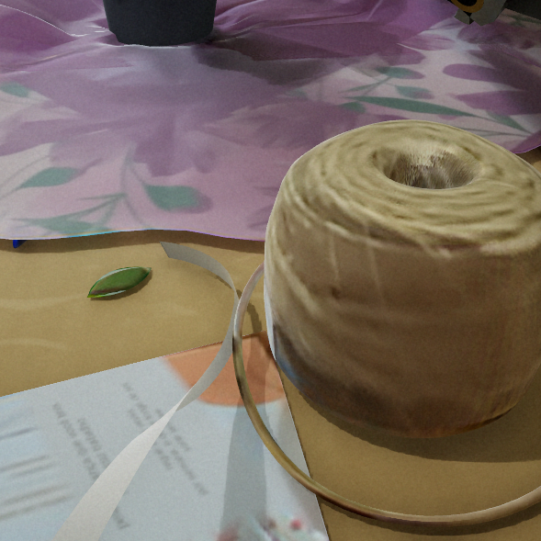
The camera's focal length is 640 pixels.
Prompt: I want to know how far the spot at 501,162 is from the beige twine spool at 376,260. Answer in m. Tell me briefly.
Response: My estimate is 0.061 meters.

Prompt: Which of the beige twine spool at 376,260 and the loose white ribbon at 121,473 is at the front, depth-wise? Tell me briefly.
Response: The loose white ribbon sits closer.

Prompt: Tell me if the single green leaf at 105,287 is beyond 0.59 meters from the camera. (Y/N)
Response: N

